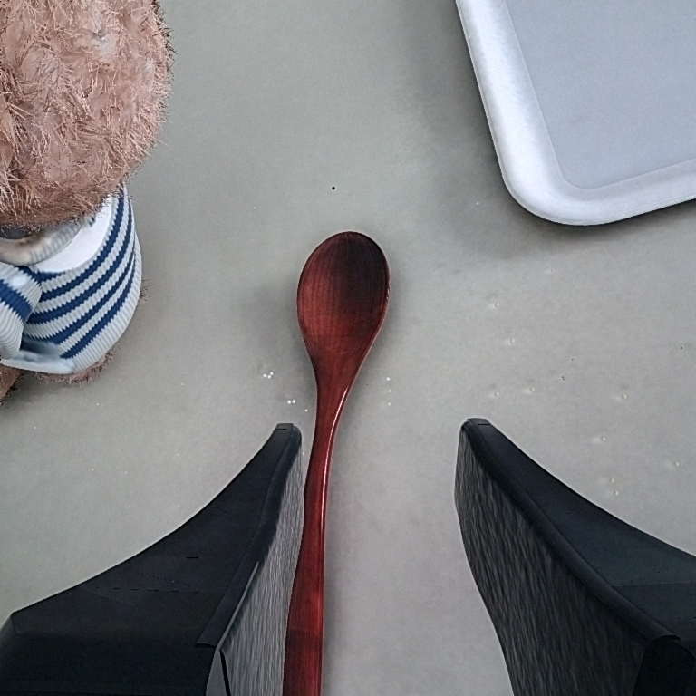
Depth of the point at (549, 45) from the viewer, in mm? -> About 241 millimeters
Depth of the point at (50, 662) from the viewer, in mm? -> About 45 millimeters
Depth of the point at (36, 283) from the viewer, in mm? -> About 193 millimeters
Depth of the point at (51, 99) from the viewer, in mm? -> About 141 millimeters
